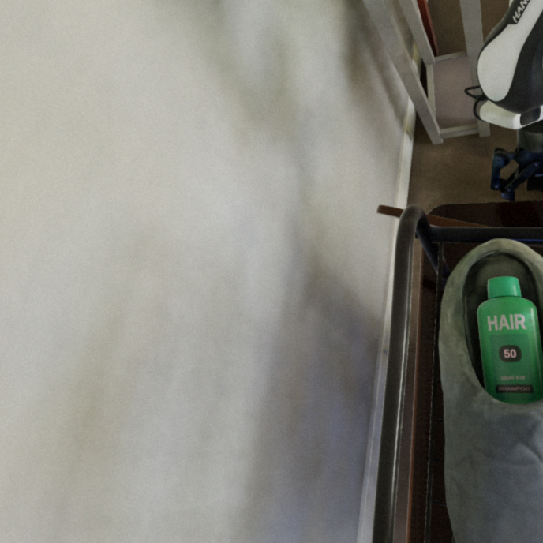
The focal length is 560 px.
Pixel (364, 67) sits 133.1 cm from the camera.
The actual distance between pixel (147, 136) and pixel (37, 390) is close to 28.5 cm.
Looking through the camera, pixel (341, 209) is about 122.0 cm away.
